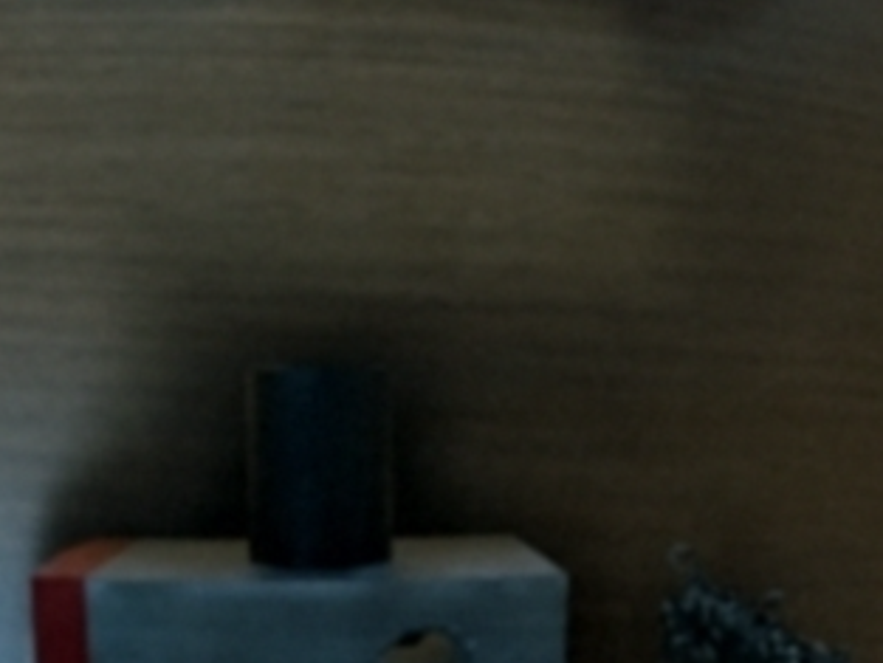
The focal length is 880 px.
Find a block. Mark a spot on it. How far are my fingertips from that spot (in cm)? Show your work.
Where the fingertips would meet: pixel (306, 657), depth ≈ 8.3 cm
Block: pixel (229, 636), depth ≈ 7.4 cm
Ahead = object depth − fingertip depth = 7.4 − 8.3 = -0.9 cm
Right of the fingertips ≈ -0.7 cm
Down from the fingertips ≈ -0.5 cm
Distance = √(ahead² + right² + down²) = √((-0.9)² + (-0.7)² + (-0.5)²) = 1.2 cm
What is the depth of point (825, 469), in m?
0.099
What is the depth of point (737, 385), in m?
0.100
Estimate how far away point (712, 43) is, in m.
0.103
